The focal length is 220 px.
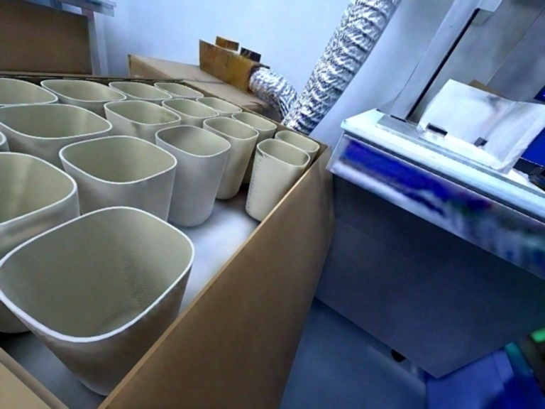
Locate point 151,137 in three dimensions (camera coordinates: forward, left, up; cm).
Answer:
(38.4, 21.0, 11.6)

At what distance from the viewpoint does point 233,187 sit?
52.6 centimetres

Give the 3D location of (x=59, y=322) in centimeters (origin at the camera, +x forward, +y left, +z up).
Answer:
(20.4, 19.7, -10.8)

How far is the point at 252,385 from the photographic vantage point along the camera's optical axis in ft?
0.744

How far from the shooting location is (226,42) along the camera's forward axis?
3.164ft

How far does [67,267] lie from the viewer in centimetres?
19.5

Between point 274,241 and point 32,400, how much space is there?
0.205m

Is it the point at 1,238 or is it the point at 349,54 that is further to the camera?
the point at 349,54

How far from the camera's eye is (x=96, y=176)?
1.008 feet

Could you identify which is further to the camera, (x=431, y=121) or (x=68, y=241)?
(x=431, y=121)

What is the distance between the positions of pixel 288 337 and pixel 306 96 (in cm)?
67.2

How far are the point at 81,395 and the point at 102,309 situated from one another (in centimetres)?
7.8

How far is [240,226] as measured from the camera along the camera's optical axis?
1.595ft

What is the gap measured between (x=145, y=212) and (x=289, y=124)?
0.677 meters

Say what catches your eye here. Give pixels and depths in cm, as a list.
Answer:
- silver duct hose (324, 89): 67.4 cm
- white fixture (506, 129): 44.7 cm
- brown box (216, 58): 99.3 cm

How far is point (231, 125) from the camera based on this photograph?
0.530 m

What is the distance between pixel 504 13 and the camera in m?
0.656

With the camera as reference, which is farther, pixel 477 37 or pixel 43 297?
pixel 477 37
